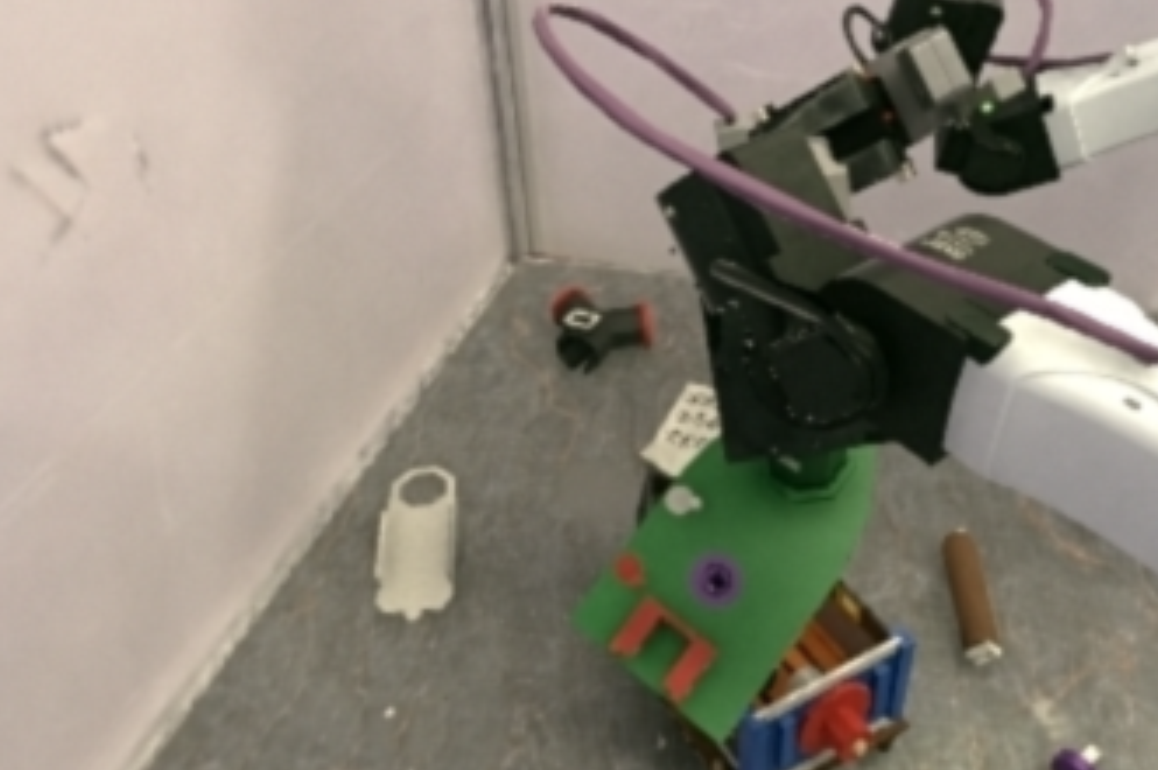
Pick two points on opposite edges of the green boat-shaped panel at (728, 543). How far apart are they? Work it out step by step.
Real size ≈ 10.9 cm
Edge pixels: (665, 496), (815, 608)
Apparent size = √((815 − 665)² + (608 − 496)²) = 187 px
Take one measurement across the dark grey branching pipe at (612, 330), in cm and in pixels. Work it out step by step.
Real size ≈ 9.5 cm
Edge pixels: (563, 330), (650, 330)
Apparent size = 650 − 563 = 87 px
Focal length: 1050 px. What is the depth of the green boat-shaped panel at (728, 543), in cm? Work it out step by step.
Distance from the camera = focal length × real size ÷ apparent size = 1050 × 10.9 ÷ 187 = 61.2 cm
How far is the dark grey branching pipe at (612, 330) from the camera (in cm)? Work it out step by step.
Distance from the camera = focal length × real size ÷ apparent size = 1050 × 9.5 ÷ 87 = 114.7 cm
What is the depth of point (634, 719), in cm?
77.2
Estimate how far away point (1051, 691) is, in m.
0.765
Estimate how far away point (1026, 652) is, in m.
0.793
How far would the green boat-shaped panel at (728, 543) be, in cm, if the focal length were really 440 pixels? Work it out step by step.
Distance from the camera = focal length × real size ÷ apparent size = 440 × 10.9 ÷ 187 = 25.6 cm
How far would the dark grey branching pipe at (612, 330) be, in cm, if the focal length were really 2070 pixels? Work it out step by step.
Distance from the camera = focal length × real size ÷ apparent size = 2070 × 9.5 ÷ 87 = 226.0 cm
